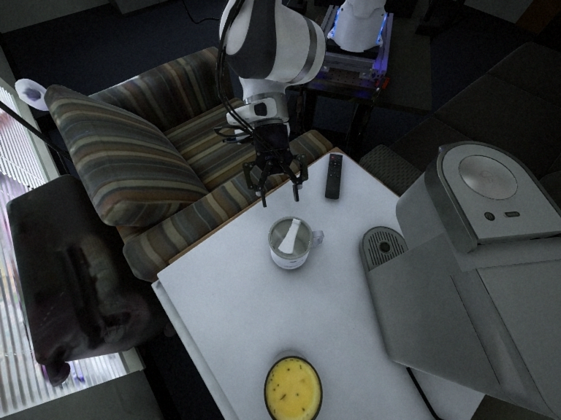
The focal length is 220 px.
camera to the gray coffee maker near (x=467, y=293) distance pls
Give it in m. 0.231 m
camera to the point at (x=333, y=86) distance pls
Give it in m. 0.737 m
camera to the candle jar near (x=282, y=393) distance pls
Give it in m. 0.326 m
